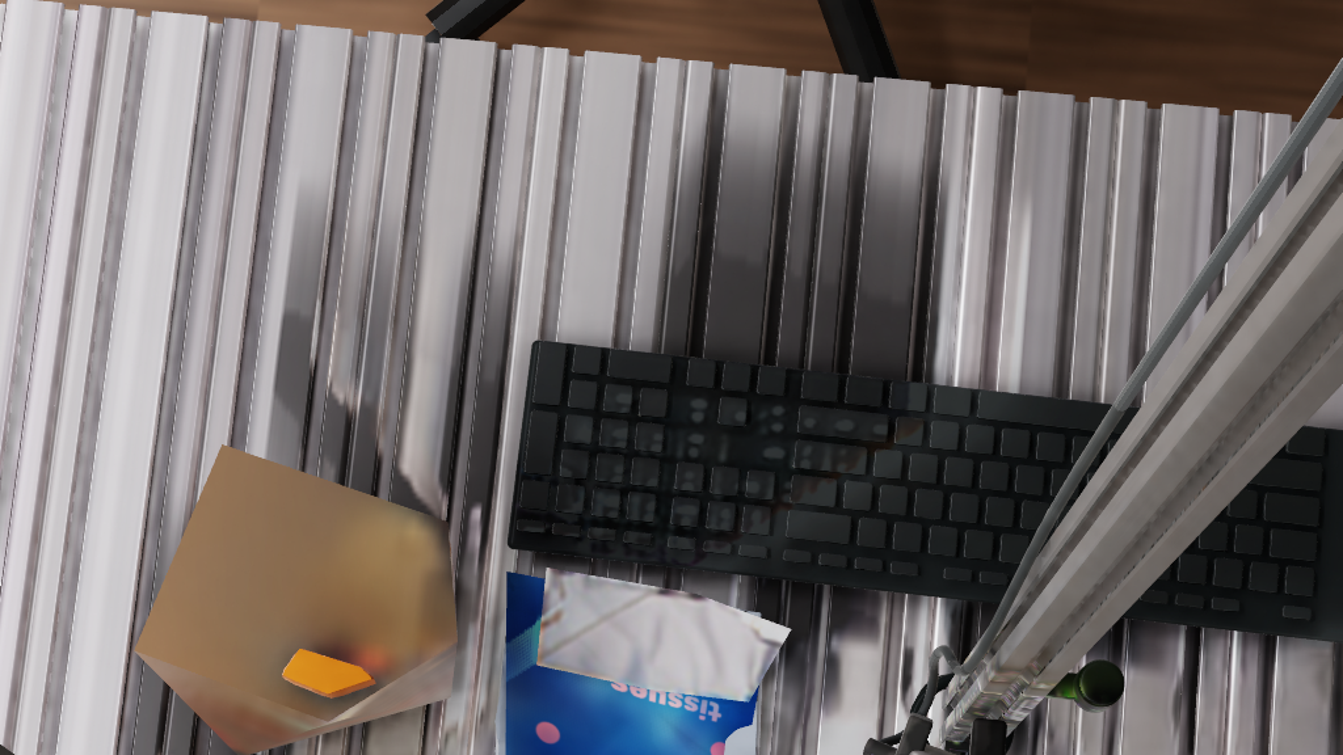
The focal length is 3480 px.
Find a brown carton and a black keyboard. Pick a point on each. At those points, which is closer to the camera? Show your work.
Brown carton: at (251, 641), depth: about 168.3 cm
Black keyboard: at (665, 442), depth: about 186.1 cm
Compare the depths: 168.3 < 186.1
Closer to the camera: brown carton
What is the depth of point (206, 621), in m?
1.69
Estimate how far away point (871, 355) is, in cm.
188.9
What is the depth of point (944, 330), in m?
1.89
